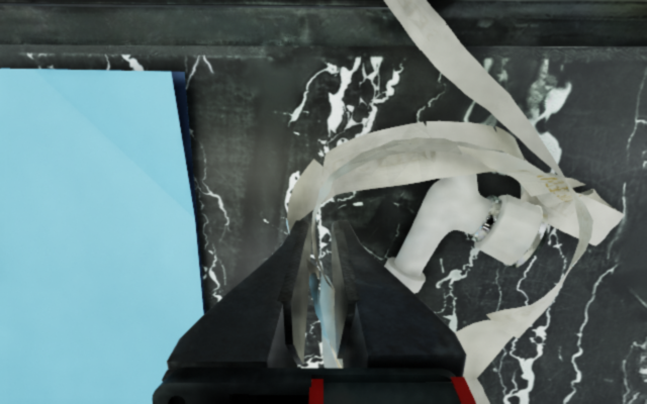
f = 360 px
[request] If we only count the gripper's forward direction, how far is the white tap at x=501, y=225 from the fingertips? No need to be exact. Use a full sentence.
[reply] Measured along the approach axis, the fingertips are short of the white tap at x=501, y=225 by 5 centimeters.
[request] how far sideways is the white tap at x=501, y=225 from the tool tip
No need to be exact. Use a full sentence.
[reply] Laterally, the white tap at x=501, y=225 lies away from the gripper tips by 10 centimeters to the right.
